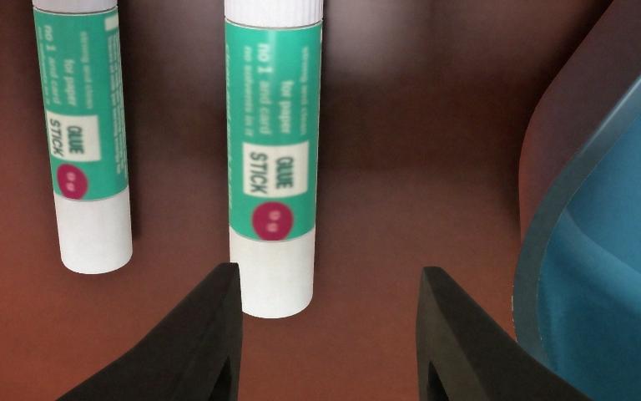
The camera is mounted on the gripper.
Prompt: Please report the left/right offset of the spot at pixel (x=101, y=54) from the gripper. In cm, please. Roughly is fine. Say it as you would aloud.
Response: Five centimetres left

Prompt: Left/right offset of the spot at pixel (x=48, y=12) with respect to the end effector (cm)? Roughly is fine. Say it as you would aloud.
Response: Six centimetres left

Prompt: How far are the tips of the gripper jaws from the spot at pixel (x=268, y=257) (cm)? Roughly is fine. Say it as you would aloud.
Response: Seven centimetres

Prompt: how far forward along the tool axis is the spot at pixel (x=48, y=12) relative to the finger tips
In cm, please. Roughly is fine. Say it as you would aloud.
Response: Seven centimetres

